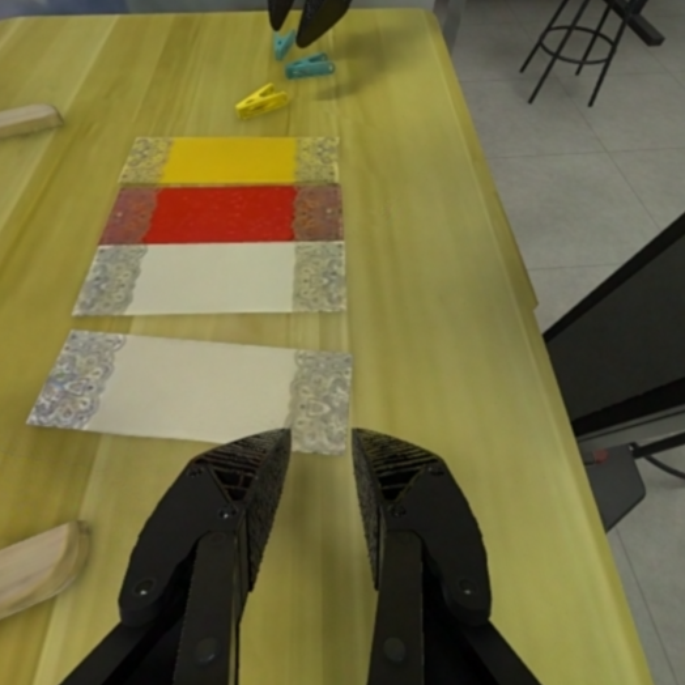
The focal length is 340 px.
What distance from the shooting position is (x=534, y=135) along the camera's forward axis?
1563 mm

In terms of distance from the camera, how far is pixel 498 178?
4.688 ft

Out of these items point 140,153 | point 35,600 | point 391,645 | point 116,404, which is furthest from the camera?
point 140,153

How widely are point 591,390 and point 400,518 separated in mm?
404

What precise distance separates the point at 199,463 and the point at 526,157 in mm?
1815

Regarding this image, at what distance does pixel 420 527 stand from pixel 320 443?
133mm

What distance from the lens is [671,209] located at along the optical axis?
136.7cm

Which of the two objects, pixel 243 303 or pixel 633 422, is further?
pixel 633 422

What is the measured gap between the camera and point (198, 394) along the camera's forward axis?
0.223 m

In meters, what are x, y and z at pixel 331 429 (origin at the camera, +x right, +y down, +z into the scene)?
(-0.009, 0.056, 0.215)

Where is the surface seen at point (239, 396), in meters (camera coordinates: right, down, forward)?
(-0.070, 0.037, 0.223)

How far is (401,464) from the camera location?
112 millimetres

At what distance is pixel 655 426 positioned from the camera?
0.359 metres

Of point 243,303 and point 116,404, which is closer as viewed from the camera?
point 116,404

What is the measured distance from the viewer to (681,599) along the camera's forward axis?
804mm

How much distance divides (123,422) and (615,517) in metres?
0.784

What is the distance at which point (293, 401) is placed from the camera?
0.730 feet
